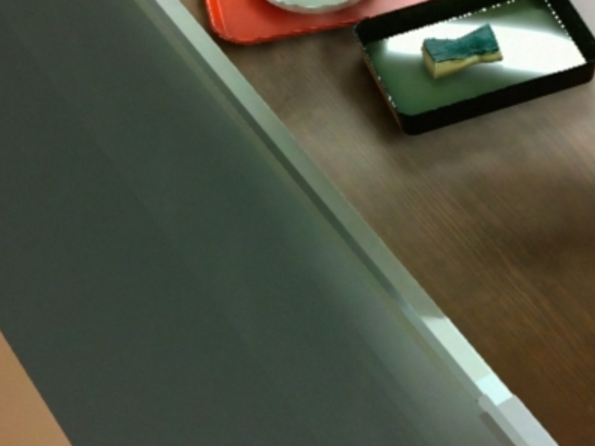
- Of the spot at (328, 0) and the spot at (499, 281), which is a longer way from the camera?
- The spot at (328, 0).
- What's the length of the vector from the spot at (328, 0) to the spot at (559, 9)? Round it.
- 1 ft.
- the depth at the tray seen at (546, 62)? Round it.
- 8 ft.
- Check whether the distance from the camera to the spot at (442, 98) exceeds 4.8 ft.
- Yes.
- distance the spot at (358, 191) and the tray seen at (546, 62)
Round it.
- 1 ft.
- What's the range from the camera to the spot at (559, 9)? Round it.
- 8 ft.
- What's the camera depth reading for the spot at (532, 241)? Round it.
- 7 ft.
